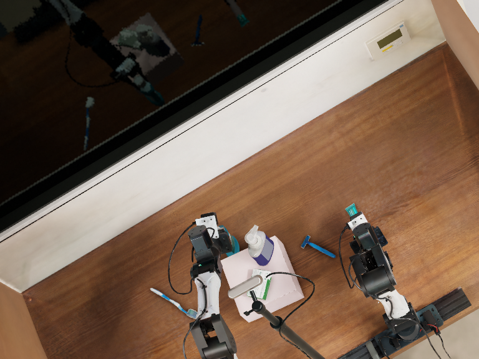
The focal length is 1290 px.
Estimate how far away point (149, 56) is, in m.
3.503
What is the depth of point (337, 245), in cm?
394.5
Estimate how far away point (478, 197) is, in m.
3.873
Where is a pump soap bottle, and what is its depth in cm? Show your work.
Pixel: (267, 245)
Edge pixels: (255, 259), (268, 237)
Span in the image = √((268 - 255)² + (259 - 237)²) = 26 px
True span ≈ 8.0 cm
Depth = focal length · true span / span in the image = 1290 · 8.0 / 26 = 396.9 cm
